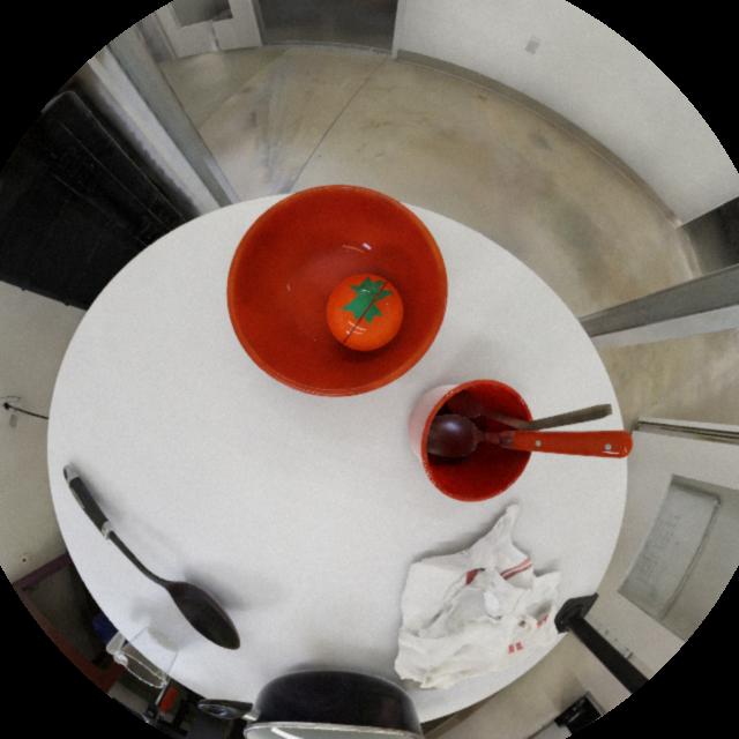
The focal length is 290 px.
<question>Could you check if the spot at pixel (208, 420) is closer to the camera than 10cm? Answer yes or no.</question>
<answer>no</answer>
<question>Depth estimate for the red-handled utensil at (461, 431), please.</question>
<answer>23.9cm</answer>
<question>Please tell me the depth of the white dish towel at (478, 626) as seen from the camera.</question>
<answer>23.1cm</answer>
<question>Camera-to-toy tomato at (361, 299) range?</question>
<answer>20.0cm</answer>
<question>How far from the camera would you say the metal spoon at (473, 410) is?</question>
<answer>22.8cm</answer>
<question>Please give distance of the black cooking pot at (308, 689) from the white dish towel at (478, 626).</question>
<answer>22.8cm</answer>
